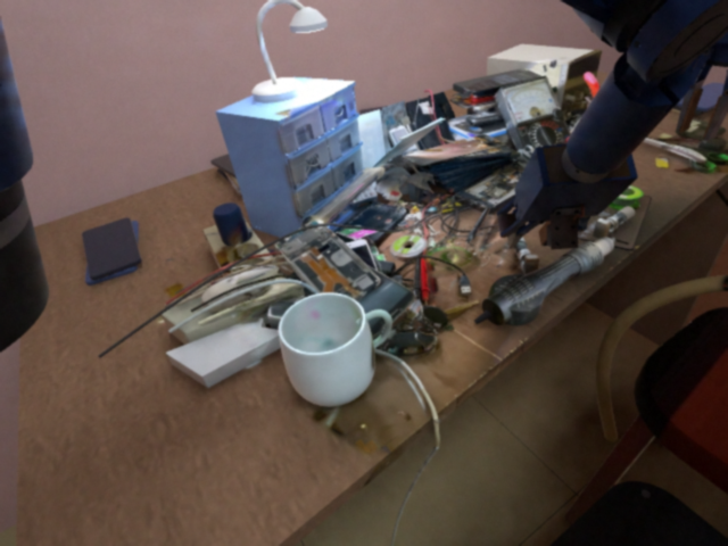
shallower of the desk lamp at x=271, y=94 and the hot air gun at x=523, y=289 ... hot air gun
the mug at x=327, y=363 distance from viewpoint (cm) ... 39.6
distance camera to the multimeter at x=537, y=117 (cm) ... 80.5
